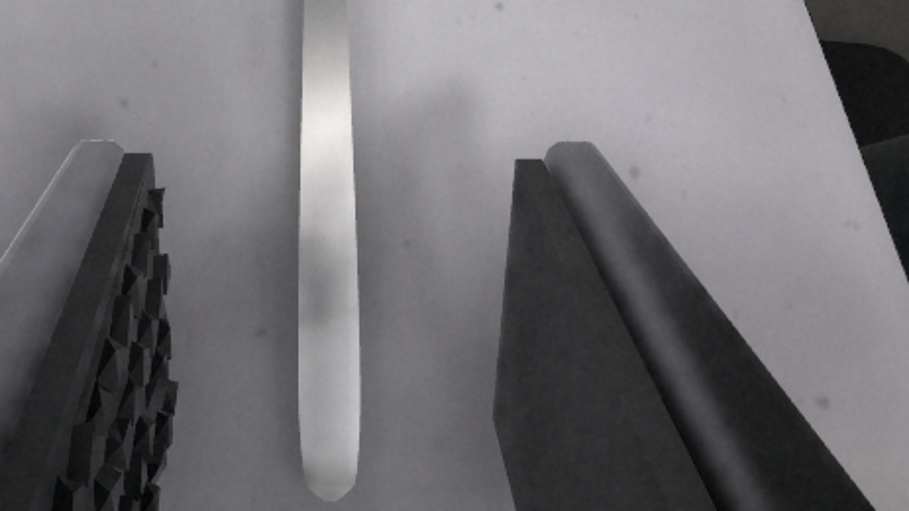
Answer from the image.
What is the remaining forward travel for the fingers to reach the metal utensil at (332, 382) in centimetres?
1.6
Is the surface at (332, 360) less than 6 cm from the gripper's fingertips? Write 1 for yes and 0 for no.
1
With depth held fixed, what translation aligns the gripper with the surface at (305, 466) in centimetres? Positive means right and down.
(-0.2, +2.9)
